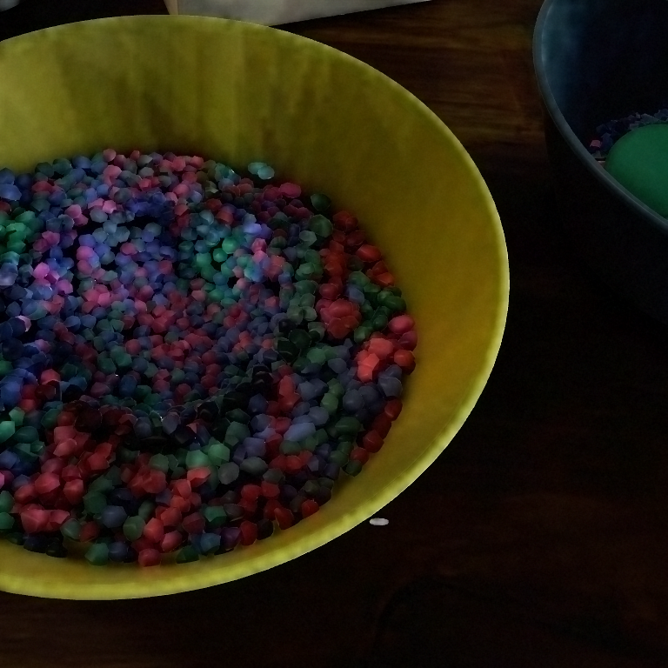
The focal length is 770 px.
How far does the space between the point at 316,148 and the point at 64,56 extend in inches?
3.18

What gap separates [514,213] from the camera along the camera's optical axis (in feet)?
0.960

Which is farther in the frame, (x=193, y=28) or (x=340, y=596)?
(x=193, y=28)

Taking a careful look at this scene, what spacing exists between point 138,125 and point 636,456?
0.624 ft

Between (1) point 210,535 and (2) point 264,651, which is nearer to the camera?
(1) point 210,535

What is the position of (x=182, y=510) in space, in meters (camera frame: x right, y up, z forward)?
(-0.035, -0.040, 0.175)

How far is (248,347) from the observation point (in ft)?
0.726

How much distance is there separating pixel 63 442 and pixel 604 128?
0.775ft

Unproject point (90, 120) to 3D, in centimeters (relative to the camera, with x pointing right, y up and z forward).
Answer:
(-7.7, 6.8, 24.4)

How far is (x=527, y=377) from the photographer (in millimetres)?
252

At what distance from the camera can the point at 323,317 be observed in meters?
0.218

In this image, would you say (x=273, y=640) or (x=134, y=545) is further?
(x=273, y=640)

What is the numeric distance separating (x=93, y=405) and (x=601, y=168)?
15.1 centimetres

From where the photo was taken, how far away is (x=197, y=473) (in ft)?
0.589

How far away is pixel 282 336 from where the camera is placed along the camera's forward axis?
216 millimetres

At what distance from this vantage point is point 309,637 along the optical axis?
202 millimetres

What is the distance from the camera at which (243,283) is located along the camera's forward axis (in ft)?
0.767
